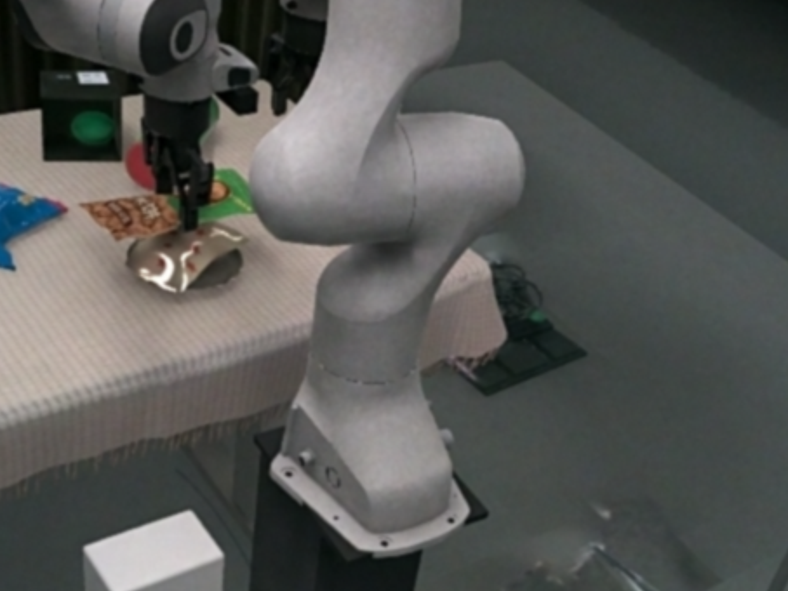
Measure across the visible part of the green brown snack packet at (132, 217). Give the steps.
Actual size ≈ 9.5 cm
Edges: (97, 222), (178, 212)
Apparent size = sqrt((178 - 97)^2 + (222 - 212)^2) = 82 px
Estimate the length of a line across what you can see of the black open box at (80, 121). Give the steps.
Actual size ≈ 12.4 cm
Edges: (80, 71), (80, 161)
Apparent size = 161 - 71 = 90 px
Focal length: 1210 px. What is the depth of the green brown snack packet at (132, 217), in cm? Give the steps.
Distance from the camera = focal length * actual size / apparent size = 1210 * 9.5 / 82 = 140.2 cm
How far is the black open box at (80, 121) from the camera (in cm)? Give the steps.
Distance from the camera = focal length * actual size / apparent size = 1210 * 12.4 / 90 = 166.7 cm
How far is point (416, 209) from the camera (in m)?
1.049
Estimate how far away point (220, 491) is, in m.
2.166
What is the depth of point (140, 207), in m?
1.403
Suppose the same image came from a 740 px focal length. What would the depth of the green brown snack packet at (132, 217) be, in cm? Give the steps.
Distance from the camera = focal length * actual size / apparent size = 740 * 9.5 / 82 = 85.7 cm
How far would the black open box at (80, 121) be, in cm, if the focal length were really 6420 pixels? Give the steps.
Distance from the camera = focal length * actual size / apparent size = 6420 * 12.4 / 90 = 884.5 cm
